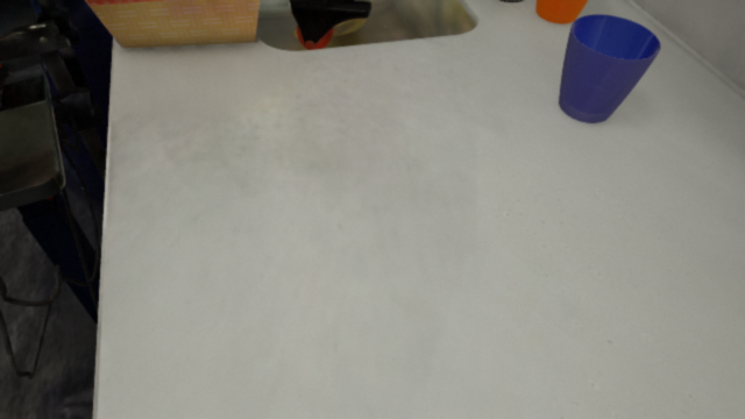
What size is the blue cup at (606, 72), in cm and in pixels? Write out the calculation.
True span ≈ 9.9 cm
Endpoints: (594, 123), (620, 17)
Span in the image = sqrt((620 - 594)^2 + (123 - 17)^2) = 109 px
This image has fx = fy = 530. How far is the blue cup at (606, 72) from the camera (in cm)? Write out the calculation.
Distance from the camera = focal length * true span / span in the image = 530 * 9.9 / 109 = 48.1 cm
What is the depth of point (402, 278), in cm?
37.8
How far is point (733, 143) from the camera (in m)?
0.504
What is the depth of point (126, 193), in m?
0.417
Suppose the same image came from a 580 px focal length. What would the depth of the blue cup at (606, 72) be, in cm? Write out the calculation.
Distance from the camera = focal length * true span / span in the image = 580 * 9.9 / 109 = 52.7 cm
